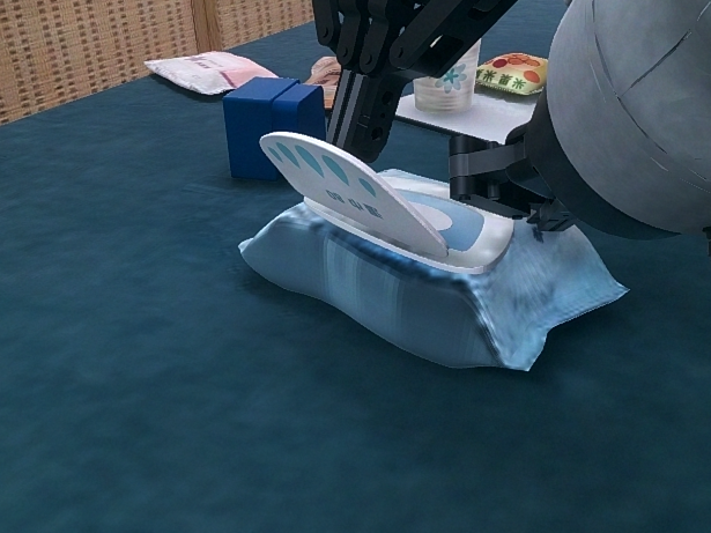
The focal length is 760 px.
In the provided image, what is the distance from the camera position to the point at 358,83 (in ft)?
1.080

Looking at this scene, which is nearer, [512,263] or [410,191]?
[512,263]

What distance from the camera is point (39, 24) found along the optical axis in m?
1.090

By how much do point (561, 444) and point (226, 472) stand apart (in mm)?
139

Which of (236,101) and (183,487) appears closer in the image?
(183,487)

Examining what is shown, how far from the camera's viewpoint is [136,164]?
0.625m

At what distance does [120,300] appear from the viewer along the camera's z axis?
43.2 cm

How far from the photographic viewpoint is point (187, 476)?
30.6cm

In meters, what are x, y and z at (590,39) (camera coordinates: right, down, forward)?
(0.056, -0.054, 0.180)

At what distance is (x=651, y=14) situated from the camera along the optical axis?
0.154m

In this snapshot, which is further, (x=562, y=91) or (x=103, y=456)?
(x=103, y=456)

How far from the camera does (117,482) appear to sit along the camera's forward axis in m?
0.305

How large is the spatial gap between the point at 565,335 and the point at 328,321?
0.123m

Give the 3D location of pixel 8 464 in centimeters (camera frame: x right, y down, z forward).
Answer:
(-14.5, 8.3, 31.6)

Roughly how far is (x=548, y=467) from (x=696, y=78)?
19.5 centimetres

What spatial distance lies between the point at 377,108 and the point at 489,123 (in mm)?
369

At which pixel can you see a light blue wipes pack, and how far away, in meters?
[524,283], 0.371 meters

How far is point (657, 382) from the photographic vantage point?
13.84 inches
